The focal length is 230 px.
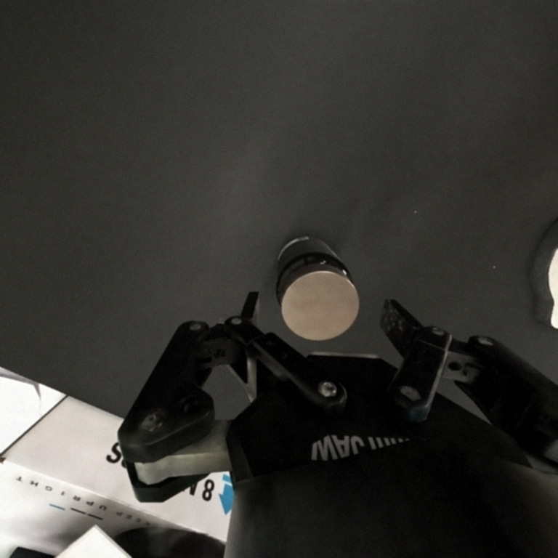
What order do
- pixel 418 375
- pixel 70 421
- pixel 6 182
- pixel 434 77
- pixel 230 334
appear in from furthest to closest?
pixel 70 421 → pixel 6 182 → pixel 434 77 → pixel 230 334 → pixel 418 375

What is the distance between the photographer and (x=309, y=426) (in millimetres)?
65

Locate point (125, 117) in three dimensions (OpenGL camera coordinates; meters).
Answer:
(-0.149, 0.157, -0.221)

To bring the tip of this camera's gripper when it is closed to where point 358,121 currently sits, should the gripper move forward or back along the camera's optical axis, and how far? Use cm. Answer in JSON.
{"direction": "forward", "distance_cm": 4.8}

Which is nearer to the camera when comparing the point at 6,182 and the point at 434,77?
the point at 434,77

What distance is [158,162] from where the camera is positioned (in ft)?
0.768

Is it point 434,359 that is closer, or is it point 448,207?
point 434,359

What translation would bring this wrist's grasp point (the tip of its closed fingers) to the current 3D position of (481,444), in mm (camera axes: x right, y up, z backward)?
(26, -29, 108)

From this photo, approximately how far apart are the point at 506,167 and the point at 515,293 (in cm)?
15.1

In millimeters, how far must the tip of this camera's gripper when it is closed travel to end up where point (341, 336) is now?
155

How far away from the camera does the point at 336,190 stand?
241 millimetres

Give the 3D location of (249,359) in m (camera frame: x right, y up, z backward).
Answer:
(-0.012, -0.034, -0.096)

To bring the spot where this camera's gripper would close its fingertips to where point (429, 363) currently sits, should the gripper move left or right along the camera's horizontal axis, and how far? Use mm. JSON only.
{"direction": "right", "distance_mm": 26}

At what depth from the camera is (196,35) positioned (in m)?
0.199

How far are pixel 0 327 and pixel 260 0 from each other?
0.480 meters

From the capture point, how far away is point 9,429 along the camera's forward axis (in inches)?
16.13

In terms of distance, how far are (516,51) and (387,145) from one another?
0.404ft

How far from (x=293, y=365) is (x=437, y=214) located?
0.843 feet

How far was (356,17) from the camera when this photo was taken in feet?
0.634

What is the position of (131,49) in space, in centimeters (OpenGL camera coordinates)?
(-13.1, 20.4, -20.3)

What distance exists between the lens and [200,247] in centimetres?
26.4

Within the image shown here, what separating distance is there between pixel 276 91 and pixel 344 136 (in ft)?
0.247

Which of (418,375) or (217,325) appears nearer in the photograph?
(418,375)

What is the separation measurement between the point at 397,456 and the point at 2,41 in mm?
394

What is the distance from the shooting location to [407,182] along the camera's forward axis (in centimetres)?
23.7

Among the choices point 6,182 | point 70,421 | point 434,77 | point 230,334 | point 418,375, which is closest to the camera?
point 418,375

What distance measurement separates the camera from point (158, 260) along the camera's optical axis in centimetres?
27.0
